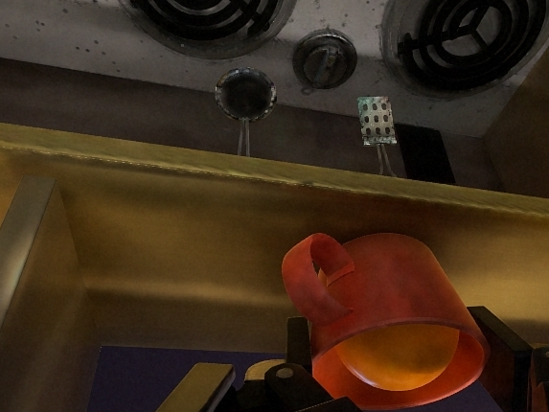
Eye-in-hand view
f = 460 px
<question>Compute the depth of the hob knob at x=330, y=62 in camera coordinates. Report lengths in inches. Round it. Just the number.</question>
<answer>14</answer>
<question>How long would a straight line from point x=349, y=60 to the hanging spatula at x=371, y=142 be (inches)? Round it. Just the number.</question>
<answer>4</answer>
<question>Report the depth value at point x=365, y=152. Report lengths in inches. Round it. Just the number.</question>
<answer>16</answer>
<question>How far does the hanging spoon at x=248, y=84 lie from the point of view of this shot (inches)? Round it. Just the number.</question>
<answer>13</answer>
